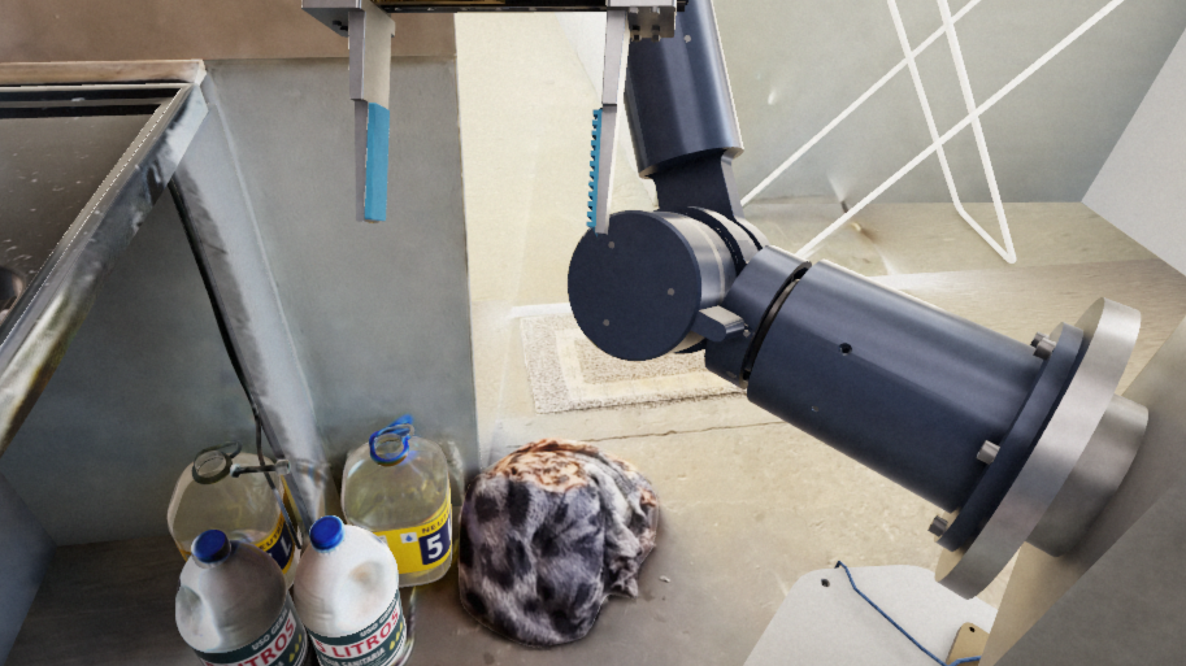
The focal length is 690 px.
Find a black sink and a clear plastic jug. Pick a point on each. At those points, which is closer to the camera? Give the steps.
Black sink: at (21, 192), depth ≈ 62.2 cm
Clear plastic jug: at (408, 478), depth ≈ 112.1 cm
Depths: 62.2 < 112.1
Closer: black sink
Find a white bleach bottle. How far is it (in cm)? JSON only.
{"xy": [353, 606], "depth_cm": 102.2}
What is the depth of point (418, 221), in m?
0.99
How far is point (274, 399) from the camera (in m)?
0.99
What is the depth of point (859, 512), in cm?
145.7
